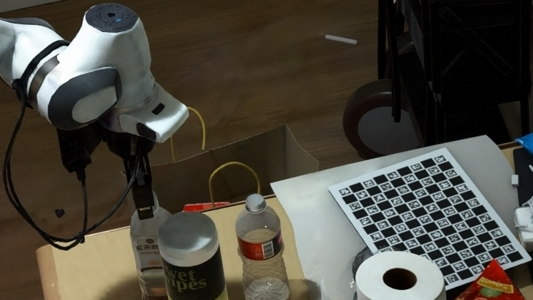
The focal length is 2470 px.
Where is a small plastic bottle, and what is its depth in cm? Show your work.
Pixel: (257, 227)
Edges: (241, 260), (282, 254)
Size in pixels = √((282 - 241)² + (260 - 254)²) = 41 px
True size ≈ 5.9 cm
Distance = focal length · true size / size in pixels = 2470 · 5.9 / 41 = 355.4 cm
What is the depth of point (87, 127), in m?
3.385
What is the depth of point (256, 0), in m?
5.339
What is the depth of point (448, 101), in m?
4.309
